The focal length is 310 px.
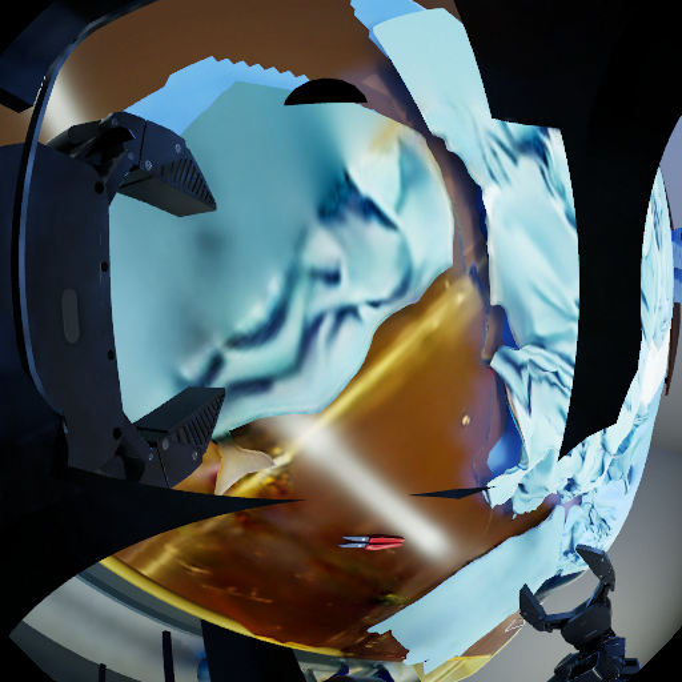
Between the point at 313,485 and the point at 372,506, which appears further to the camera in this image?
the point at 372,506

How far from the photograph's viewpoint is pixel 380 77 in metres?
0.283

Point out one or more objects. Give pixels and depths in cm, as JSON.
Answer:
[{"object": "red handled thread snippers", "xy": [373, 545], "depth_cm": 34.4}, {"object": "light blue cloth", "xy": [537, 549], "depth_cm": 60.7}]

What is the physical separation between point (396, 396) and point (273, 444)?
0.144 metres

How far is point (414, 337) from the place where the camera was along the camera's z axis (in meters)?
0.338

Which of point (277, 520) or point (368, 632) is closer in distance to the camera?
point (277, 520)

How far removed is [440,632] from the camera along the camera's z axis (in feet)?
1.604

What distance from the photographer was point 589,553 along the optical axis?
26.6 cm

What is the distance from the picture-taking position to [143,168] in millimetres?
91

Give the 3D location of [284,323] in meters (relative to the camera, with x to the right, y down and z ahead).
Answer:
(-0.042, -0.013, 0.227)

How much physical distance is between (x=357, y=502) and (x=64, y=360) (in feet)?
1.157

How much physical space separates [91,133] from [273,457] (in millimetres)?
293

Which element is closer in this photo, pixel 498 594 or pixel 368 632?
pixel 368 632

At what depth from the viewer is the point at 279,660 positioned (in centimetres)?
41.1

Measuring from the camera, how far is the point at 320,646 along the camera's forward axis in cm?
35.3

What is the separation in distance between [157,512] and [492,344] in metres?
0.444

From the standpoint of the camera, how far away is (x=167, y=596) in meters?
0.245

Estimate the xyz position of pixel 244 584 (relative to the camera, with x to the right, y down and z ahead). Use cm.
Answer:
(-12.1, 30.5, 28.6)
